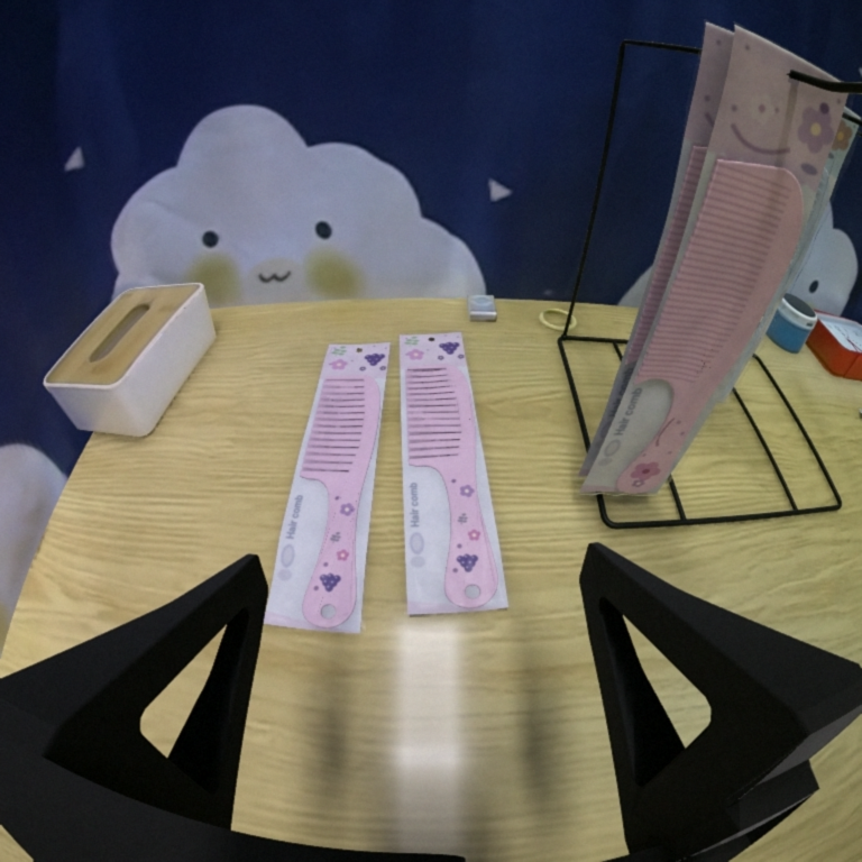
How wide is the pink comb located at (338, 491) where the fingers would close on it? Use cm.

6.2 cm.

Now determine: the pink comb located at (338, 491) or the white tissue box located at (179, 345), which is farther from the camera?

The white tissue box.

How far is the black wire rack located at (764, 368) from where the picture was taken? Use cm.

38.3 cm.

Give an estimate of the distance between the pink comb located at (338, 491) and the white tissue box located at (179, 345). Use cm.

21.8 cm.

